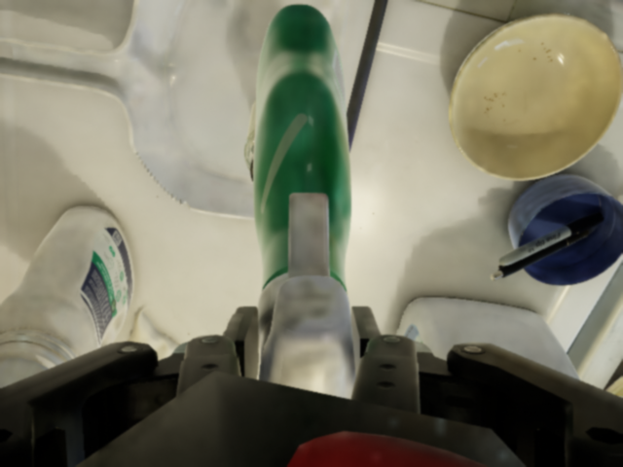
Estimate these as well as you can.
At what distance from the camera does the felt marker at pixel (508, 256) appear? Report lengths in cm. Roughly is fine.
Answer:
55
The small white detergent bottle at pixel (96, 269) is how far from the camera? Report lengths in cm. Roughly is fine.
Answer:
53
I'd like to know which is nearer the camera: the cream bowl at pixel (510, 91) or pixel (540, 442).
Answer:
pixel (540, 442)
